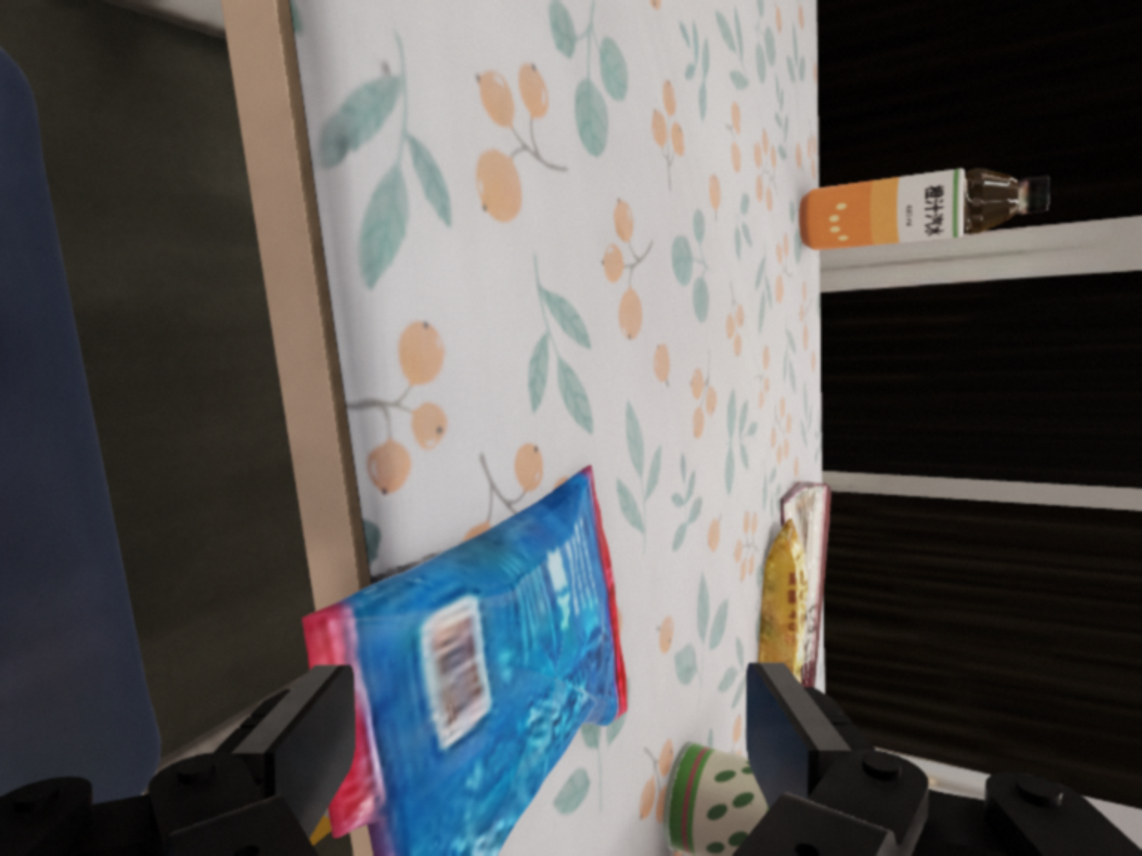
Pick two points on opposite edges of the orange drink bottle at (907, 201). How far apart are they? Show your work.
Real size ≈ 6.3 cm
Endpoints: (904, 176), (913, 242)
Size in the image = √((913 - 904)² + (242 - 176)²) = 67 px
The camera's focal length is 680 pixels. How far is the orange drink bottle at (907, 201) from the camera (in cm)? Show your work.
Depth = focal length · real size / size in the image = 680 · 6.3 / 67 = 63.9 cm
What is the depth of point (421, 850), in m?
0.205
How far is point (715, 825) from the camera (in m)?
0.410
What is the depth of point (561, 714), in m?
0.258
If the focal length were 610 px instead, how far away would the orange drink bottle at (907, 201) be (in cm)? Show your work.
Depth = focal length · real size / size in the image = 610 · 6.3 / 67 = 57.4 cm
